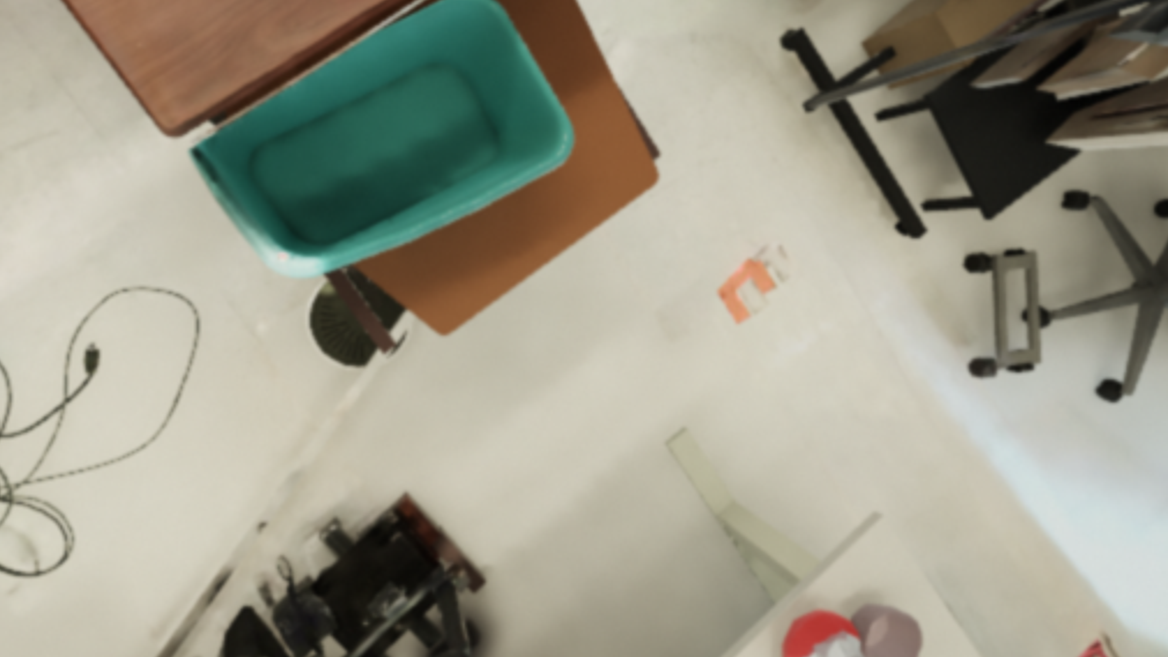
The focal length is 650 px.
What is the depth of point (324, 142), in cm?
89.3
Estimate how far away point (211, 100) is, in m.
0.736
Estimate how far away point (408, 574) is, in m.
1.457
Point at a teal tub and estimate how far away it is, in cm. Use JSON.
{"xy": [322, 193], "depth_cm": 89.6}
